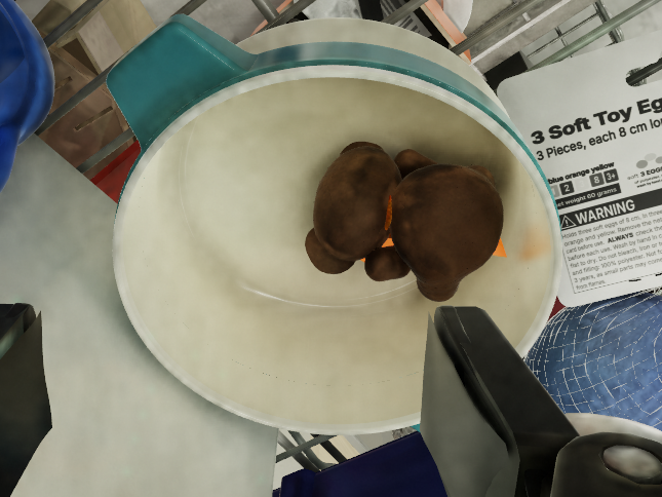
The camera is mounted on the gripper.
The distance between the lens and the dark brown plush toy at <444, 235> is 220 millimetres.
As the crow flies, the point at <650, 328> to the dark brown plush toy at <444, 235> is 68 millimetres.
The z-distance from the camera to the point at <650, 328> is 225 millimetres.
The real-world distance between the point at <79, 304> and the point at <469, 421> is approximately 159 millimetres.
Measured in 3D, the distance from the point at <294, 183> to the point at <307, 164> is 9 millimetres.
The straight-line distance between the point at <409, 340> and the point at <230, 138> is 96 millimetres.
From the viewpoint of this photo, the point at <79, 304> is 214 millimetres away.
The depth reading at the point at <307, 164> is 247 millimetres.
